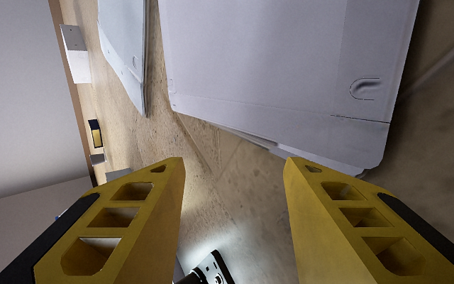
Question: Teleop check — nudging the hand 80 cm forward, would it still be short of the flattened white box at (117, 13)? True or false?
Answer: False.

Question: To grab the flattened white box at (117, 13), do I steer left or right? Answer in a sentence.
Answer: Relative to my fingers, the flattened white box at (117, 13) is on my left.

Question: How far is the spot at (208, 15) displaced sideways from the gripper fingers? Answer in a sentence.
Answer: The left-right offset of the spot at (208, 15) with respect to the end effector is 1.9 cm to the left.

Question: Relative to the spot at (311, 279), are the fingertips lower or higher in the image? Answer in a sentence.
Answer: The fingertips are higher in the image.

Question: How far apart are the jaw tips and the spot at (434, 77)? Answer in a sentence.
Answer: Distance from the claw tips to the spot at (434, 77) is estimated at 9.5 cm.

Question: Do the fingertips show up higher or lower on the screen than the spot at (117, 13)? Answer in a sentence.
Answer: The fingertips are lower in the picture.

